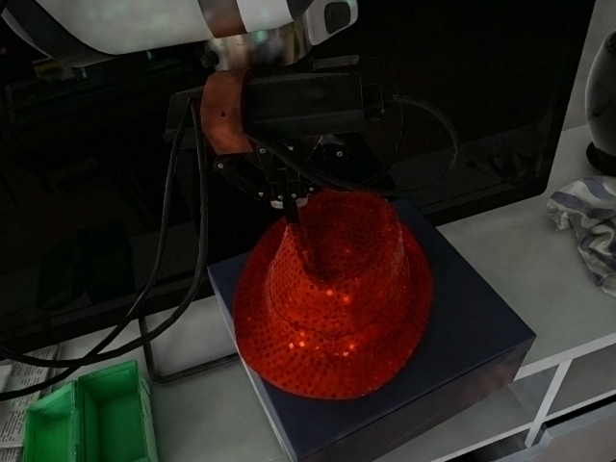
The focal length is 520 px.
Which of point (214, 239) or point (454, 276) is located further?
point (214, 239)

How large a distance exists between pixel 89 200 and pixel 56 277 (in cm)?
12.8

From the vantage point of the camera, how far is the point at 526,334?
598mm

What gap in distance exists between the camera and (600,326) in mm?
735

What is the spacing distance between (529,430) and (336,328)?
1.856 feet

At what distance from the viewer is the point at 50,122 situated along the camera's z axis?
555 mm

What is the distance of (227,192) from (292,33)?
0.334m

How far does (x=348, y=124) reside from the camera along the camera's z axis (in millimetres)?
348

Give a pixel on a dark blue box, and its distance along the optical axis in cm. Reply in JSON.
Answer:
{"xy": [403, 418], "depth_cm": 56.9}

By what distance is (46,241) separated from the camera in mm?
639

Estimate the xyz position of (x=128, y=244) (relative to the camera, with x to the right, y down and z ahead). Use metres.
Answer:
(-0.237, 0.018, 0.682)

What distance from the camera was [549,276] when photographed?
0.809m

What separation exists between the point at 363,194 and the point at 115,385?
1.375 feet

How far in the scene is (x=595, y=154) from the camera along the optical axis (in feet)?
3.345

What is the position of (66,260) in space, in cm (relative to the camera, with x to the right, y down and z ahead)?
(-31.0, 3.8, 66.6)

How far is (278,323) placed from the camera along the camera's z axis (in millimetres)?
515

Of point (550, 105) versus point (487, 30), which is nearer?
point (487, 30)

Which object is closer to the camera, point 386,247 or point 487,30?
point 386,247
